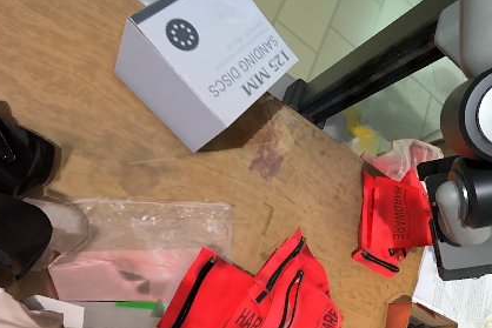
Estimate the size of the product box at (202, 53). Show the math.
Real span ≈ 20.0 cm
Endpoints: (141, 100), (260, 9)
Span in pixels = √((260 − 141)² + (100 − 9)²) = 150 px
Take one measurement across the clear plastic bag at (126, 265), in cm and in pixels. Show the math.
Real span ≈ 11.5 cm
Endpoints: (125, 300), (128, 210)
Span in pixels = √((128 − 125)² + (300 − 210)²) = 90 px
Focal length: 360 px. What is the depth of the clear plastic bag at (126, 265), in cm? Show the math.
Depth = focal length × real span / span in pixels = 360 × 11.5 / 90 = 46.0 cm
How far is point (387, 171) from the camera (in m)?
1.248
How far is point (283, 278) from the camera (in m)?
0.481
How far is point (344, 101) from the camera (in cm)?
110.2
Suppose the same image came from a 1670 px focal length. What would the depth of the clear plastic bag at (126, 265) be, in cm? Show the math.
Depth = focal length × real span / span in pixels = 1670 × 11.5 / 90 = 213.4 cm
